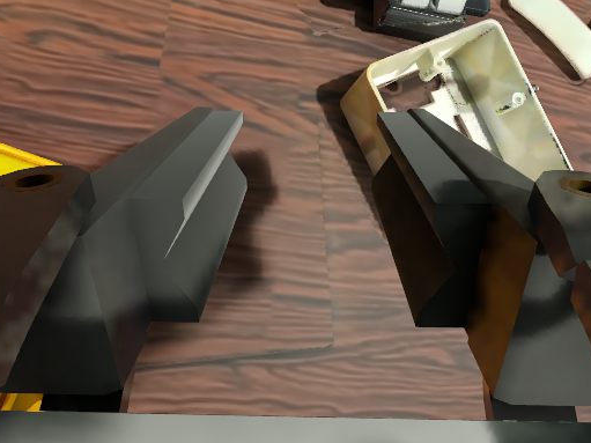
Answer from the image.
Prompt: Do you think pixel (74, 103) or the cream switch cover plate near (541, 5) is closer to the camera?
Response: The closer one is pixel (74, 103).

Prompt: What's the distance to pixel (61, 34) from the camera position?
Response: Pixel (61, 34) sits about 6.7 in away.

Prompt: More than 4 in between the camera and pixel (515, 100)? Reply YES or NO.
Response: YES

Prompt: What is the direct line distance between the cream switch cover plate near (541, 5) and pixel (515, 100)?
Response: About 3.1 in apart.

